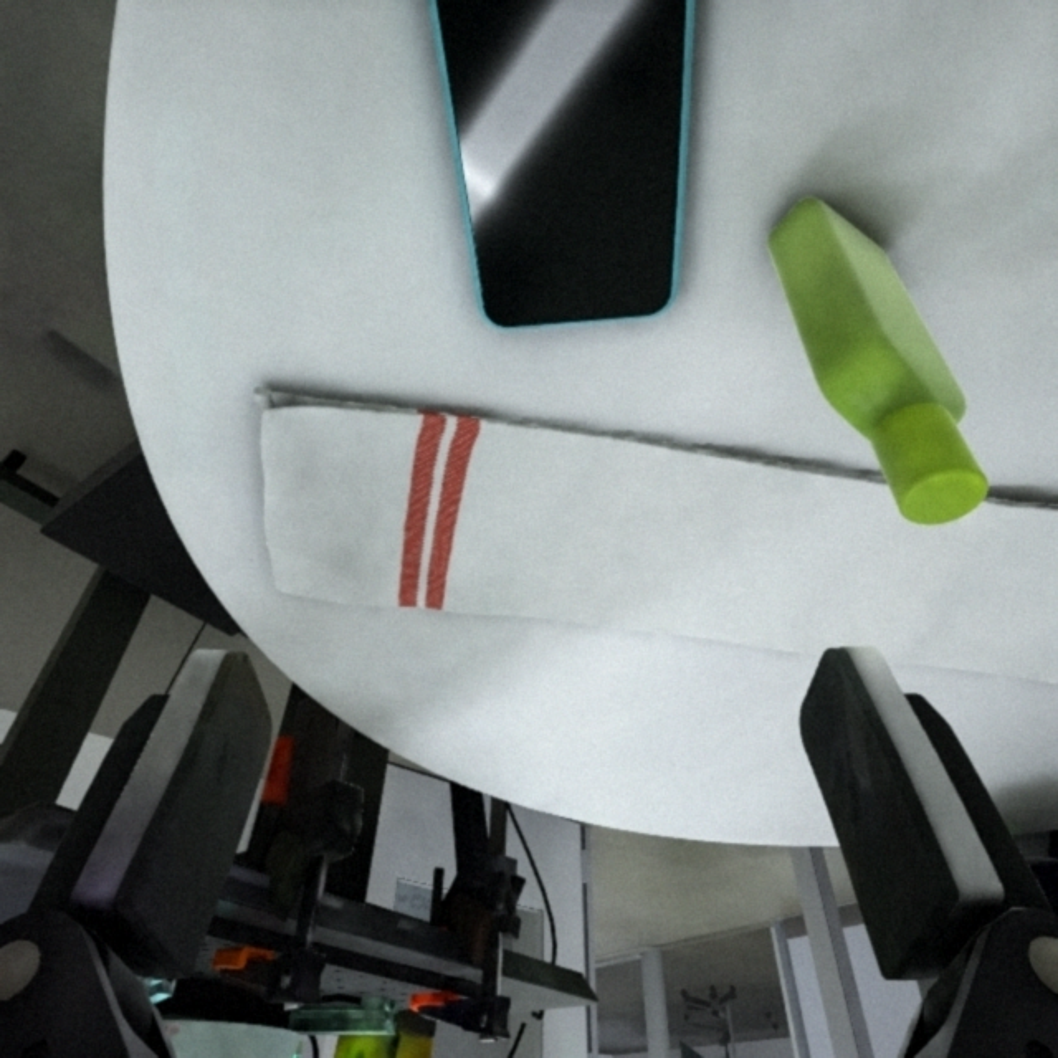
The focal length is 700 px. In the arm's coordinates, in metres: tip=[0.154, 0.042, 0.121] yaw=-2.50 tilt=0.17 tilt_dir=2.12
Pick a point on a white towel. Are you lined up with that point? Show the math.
White towel: pixel (721, 579)
Spot straight below the gripper: (539, 204)
Gap right in the image ≈ 0.100 m
Gap up in the image ≈ -0.202 m
Image right, in the arm's axes = (cos(yaw), sin(yaw)) = (cos(-2.50), sin(-2.50)) = (-0.801, -0.598)
Image up, in the arm's axes = (-sin(yaw), cos(yaw)) = (0.598, -0.801)
Move = gap right × image right + gap up × image up = 0.100 × (-0.801, -0.598) + (-0.202) × (0.598, -0.801) = (-0.201, 0.102) m
Goal = tip + move = (0.154, 0.042) + (-0.201, 0.102) = (-0.047, 0.144) m
Distance to move = √((-0.201)² + 0.102²) = 0.225 m
Lined up (within 0.02 m)? 0.225 ≥ 0.02, so no
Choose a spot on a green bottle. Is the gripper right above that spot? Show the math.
Green bottle: pixel (827, 278)
Spot straight below the gripper: (539, 204)
Gap right in the image ≈ 0.083 m
Gap up in the image ≈ -0.004 m
Image right, in the arm's axes = (cos(yaw), sin(yaw)) = (cos(-2.50), sin(-2.50)) = (-0.801, -0.598)
Image up, in the arm's axes = (-sin(yaw), cos(yaw)) = (0.598, -0.801)
Move = gap right × image right + gap up × image up = 0.083 × (-0.801, -0.598) + (-0.004) × (0.598, -0.801) = (-0.069, -0.046) m
Goal = tip + move = (0.154, 0.042) + (-0.069, -0.046) = (0.085, -0.004) m
Distance to move = √((-0.069)² + (-0.046)²) = 0.083 m
Lined up (within 0.02 m)? 0.083 ≥ 0.02, so no
